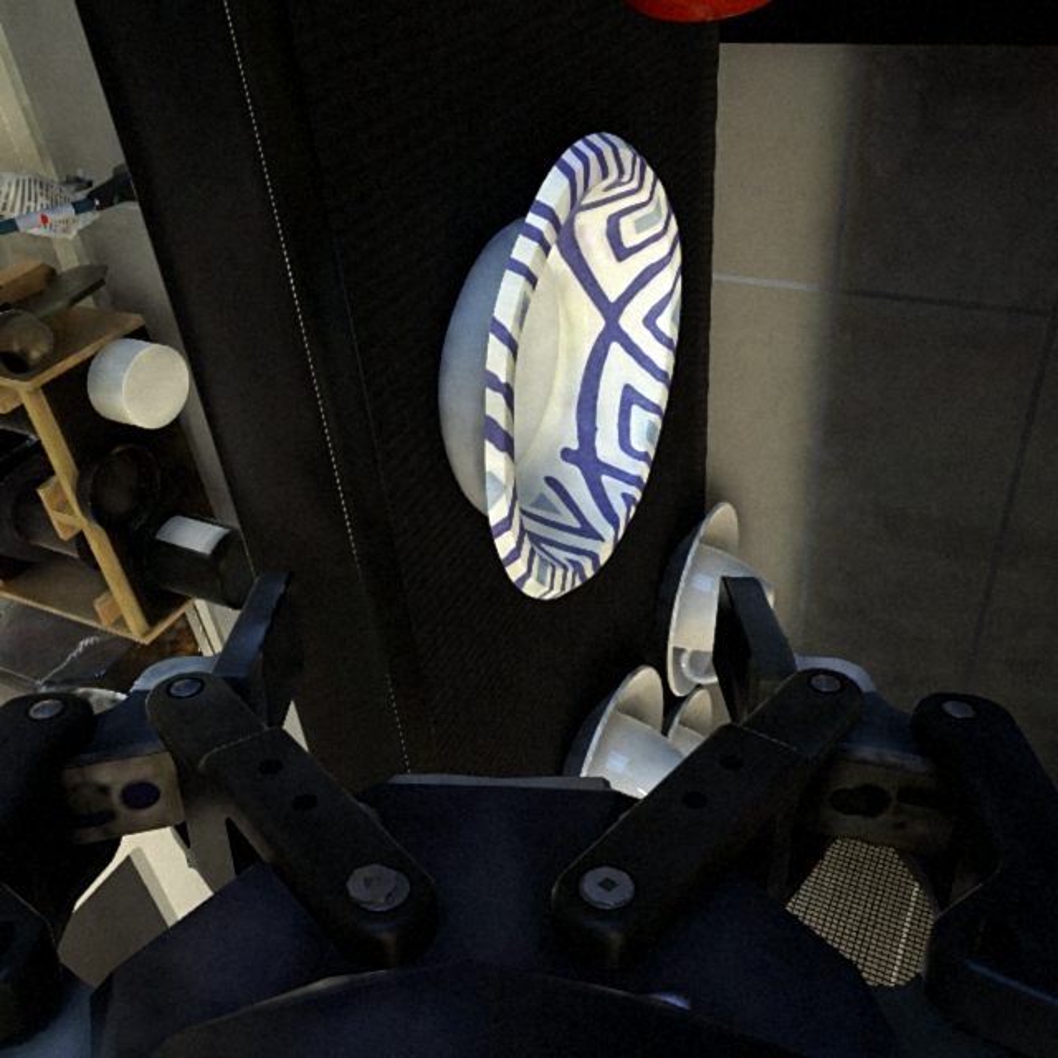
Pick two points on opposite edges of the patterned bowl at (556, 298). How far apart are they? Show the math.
Physical size ≈ 14.0 cm
Edges: (505, 570), (614, 135)
Apparent size = √((614 - 505)² + (570 - 135)²) = 448 px
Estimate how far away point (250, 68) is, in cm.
21.8
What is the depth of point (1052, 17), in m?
0.400
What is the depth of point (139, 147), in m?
0.243
